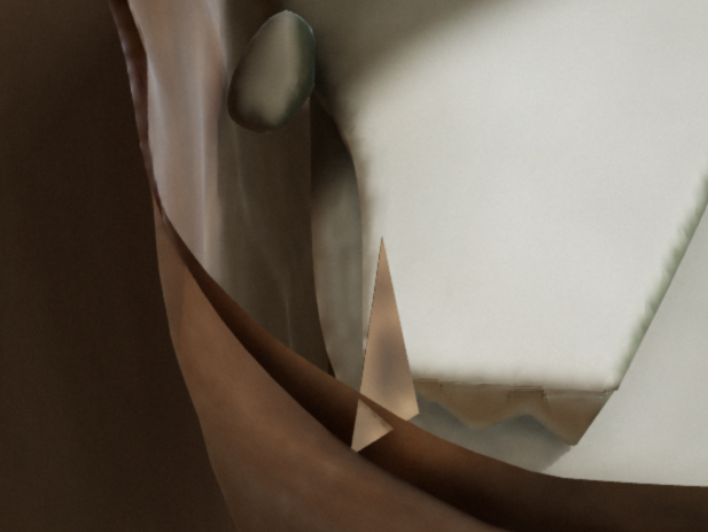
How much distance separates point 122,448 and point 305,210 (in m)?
0.190

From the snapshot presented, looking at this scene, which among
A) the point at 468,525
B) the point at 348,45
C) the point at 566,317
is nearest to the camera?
the point at 468,525

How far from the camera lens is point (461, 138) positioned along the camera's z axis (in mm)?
540

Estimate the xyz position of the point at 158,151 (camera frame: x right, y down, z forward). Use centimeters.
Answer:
(-3.5, -2.0, 46.5)

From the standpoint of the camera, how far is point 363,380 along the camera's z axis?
442 mm

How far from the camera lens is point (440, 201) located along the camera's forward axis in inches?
21.05

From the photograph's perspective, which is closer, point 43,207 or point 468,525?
point 468,525

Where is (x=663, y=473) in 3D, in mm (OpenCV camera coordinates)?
(67, 45, 567)

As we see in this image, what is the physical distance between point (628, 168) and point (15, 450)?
139mm

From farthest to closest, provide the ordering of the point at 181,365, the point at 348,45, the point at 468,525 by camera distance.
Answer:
the point at 348,45 → the point at 181,365 → the point at 468,525

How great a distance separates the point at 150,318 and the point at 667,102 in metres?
0.140

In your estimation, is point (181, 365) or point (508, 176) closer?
point (181, 365)

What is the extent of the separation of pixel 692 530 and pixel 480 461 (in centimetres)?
3.7

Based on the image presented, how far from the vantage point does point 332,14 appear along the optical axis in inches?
22.27

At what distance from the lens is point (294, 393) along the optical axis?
45.1 cm

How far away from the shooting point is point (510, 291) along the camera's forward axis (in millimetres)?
525

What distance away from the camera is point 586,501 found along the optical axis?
434mm

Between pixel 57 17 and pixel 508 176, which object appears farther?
pixel 57 17

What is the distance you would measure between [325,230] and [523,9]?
0.068m

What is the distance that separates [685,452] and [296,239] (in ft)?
0.670

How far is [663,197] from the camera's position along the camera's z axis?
0.534 m

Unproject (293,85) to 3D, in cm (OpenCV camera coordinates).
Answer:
(-1.3, -3.9, 56.2)

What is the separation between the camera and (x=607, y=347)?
1.705 feet
